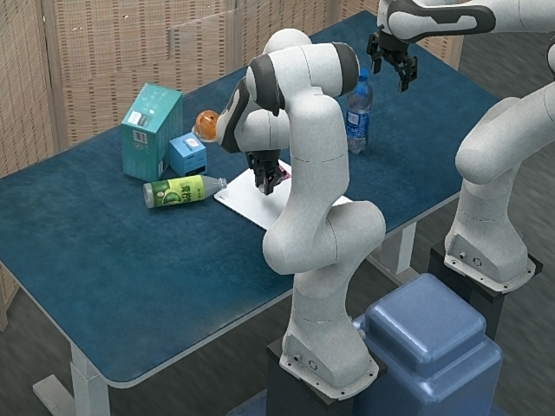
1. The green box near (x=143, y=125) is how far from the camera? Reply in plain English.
2.92 m from the camera.
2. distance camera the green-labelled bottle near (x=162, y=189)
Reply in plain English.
Somewhere near 2.91 m.
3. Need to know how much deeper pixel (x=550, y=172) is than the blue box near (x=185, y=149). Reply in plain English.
Around 1.25 m deeper.
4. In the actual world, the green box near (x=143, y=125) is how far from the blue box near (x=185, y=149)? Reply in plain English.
They're about 0.13 m apart.
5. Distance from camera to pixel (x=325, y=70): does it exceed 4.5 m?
Nope.
